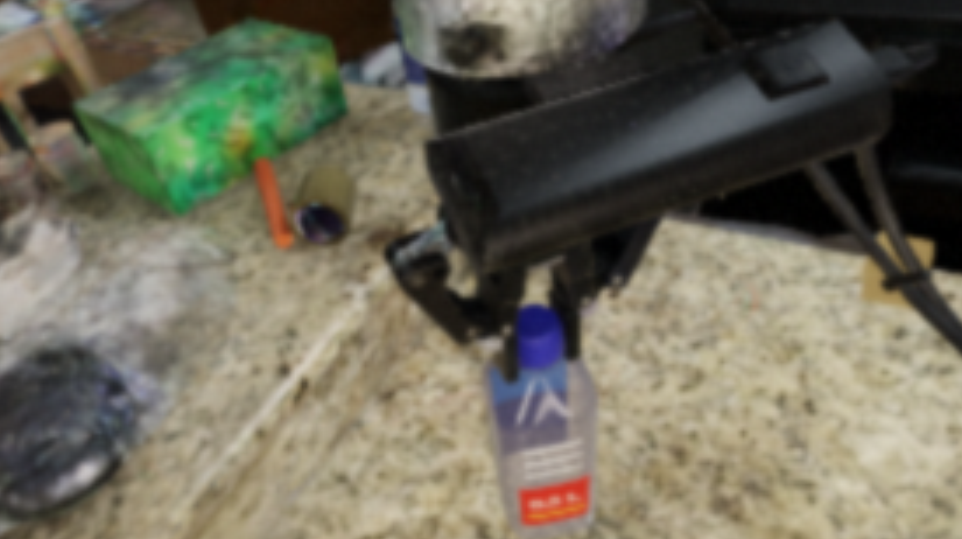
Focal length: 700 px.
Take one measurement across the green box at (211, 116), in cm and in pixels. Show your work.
True span ≈ 26.7 cm
Edges: (109, 168), (335, 55)
Apparent span = sqrt((335 - 109)^2 + (168 - 55)^2) = 253 px
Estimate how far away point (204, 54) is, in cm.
75.1
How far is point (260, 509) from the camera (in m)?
0.548
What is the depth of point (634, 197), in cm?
19.4
